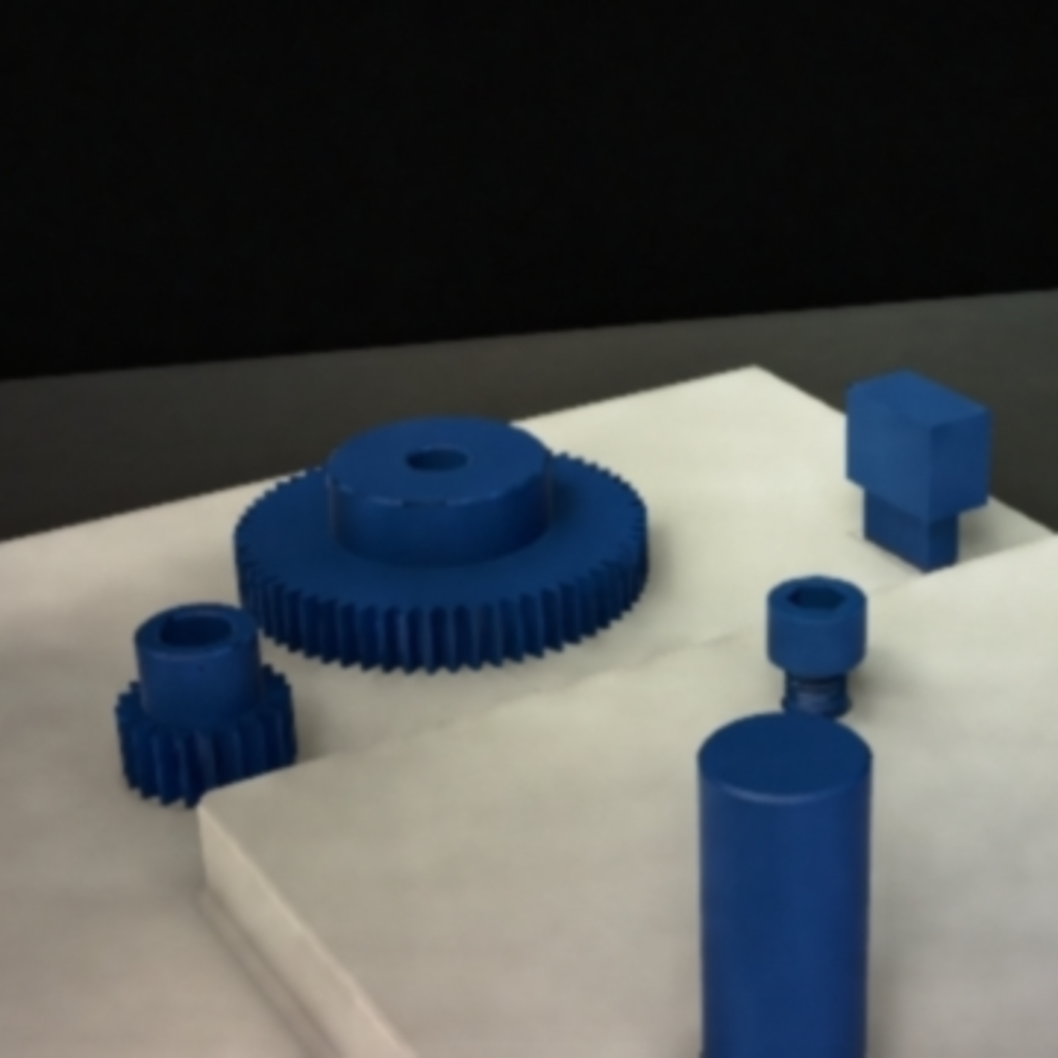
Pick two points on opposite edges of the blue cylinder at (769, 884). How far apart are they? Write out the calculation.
True size: about 1.6 cm
Opposite edges: (700, 884), (869, 884)
Size in the image = 869 - 700 = 169 px
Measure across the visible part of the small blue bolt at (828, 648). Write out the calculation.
True size: about 1.2 cm
Opposite edges: (767, 648), (866, 648)
Size in the image = 866 - 767 = 99 px
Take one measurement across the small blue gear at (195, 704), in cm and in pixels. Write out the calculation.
True size: about 2.2 cm
Opposite edges: (114, 715), (290, 692)
Size in the image = sqrt((290 - 114)^2 + (715 - 692)^2) = 177 px
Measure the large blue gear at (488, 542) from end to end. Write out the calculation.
True size: about 6.1 cm
Opposite edges: (235, 560), (645, 531)
Size in the image = sqrt((645 - 235)^2 + (560 - 531)^2) = 411 px
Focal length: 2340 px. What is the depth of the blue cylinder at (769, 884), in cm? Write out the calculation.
Depth = focal length * true size / size in the image = 2340 * 1.6 / 169 = 22.2 cm
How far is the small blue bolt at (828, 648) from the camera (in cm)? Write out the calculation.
Depth = focal length * true size / size in the image = 2340 * 1.2 / 99 = 28.4 cm
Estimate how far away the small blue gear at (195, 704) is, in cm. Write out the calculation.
Depth = focal length * true size / size in the image = 2340 * 2.2 / 177 = 29.1 cm
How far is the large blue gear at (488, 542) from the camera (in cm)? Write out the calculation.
Depth = focal length * true size / size in the image = 2340 * 6.1 / 411 = 34.7 cm
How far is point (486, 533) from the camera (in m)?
0.343
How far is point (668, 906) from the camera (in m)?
0.259
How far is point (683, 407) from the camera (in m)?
0.427
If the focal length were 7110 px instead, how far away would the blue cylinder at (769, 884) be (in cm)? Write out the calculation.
Depth = focal length * true size / size in the image = 7110 * 1.6 / 169 = 67.3 cm
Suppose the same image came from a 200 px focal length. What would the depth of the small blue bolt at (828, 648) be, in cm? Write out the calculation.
Depth = focal length * true size / size in the image = 200 * 1.2 / 99 = 2.4 cm
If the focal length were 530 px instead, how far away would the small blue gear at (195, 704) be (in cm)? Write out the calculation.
Depth = focal length * true size / size in the image = 530 * 2.2 / 177 = 6.6 cm
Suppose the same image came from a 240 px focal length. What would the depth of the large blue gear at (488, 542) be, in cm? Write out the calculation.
Depth = focal length * true size / size in the image = 240 * 6.1 / 411 = 3.6 cm
